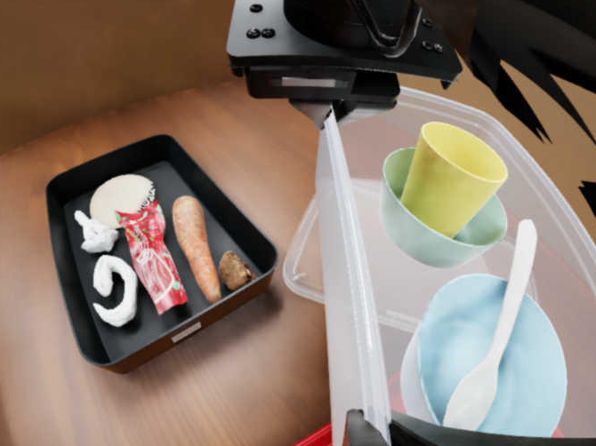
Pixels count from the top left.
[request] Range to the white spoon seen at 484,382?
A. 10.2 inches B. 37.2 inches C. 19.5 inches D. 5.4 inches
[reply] D.
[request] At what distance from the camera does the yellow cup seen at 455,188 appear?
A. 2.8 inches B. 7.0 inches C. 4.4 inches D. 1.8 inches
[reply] B.
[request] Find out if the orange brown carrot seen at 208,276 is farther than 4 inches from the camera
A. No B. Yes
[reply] B.
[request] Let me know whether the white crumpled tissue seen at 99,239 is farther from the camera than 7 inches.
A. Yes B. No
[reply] A.
